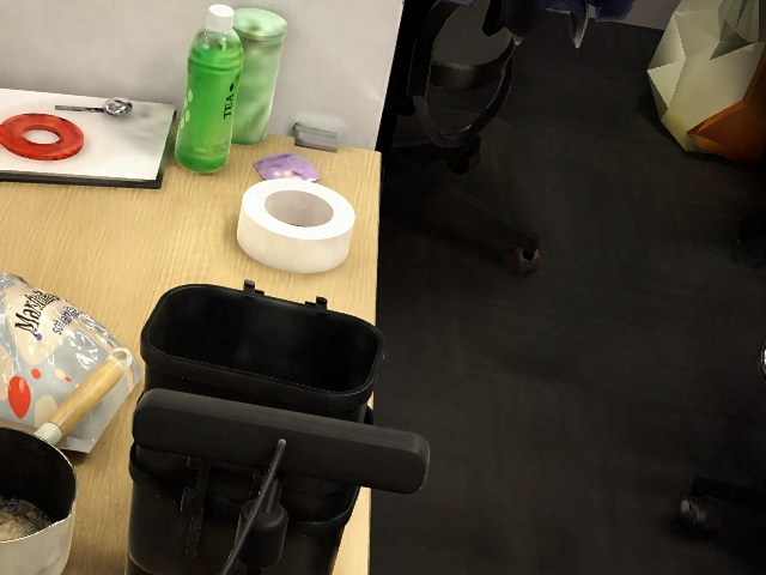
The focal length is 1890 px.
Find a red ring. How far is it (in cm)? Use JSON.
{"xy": [59, 125], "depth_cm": 232.5}
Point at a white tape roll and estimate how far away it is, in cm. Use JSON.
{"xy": [272, 212], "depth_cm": 224.3}
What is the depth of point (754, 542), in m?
3.168
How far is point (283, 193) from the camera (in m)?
2.236
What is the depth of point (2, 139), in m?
2.271
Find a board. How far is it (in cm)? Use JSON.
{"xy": [13, 177], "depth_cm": 222.6}
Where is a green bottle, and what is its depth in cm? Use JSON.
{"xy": [213, 116], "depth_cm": 228.1}
